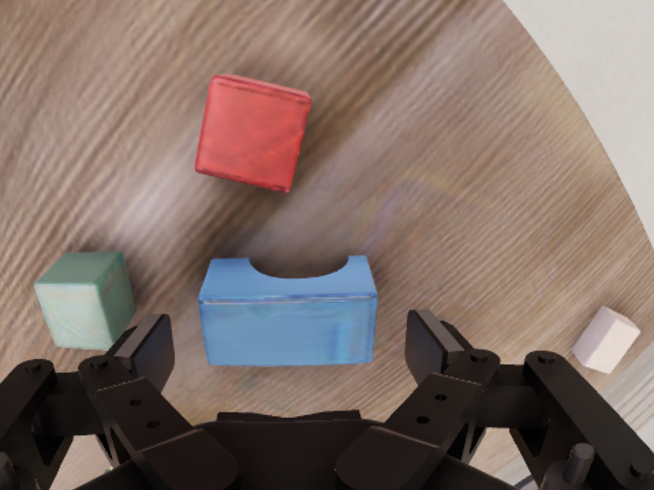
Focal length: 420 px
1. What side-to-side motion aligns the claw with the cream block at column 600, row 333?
Right by 15.9 cm.
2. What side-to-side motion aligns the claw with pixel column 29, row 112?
Left by 10.5 cm.
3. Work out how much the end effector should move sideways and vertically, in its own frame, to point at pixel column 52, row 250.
Left by 10.4 cm and up by 2.6 cm.
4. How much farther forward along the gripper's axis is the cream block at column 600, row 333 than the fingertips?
1.4 cm.
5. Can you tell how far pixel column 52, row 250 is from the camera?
16.0 cm.
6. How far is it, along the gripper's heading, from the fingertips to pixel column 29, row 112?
0.5 cm.
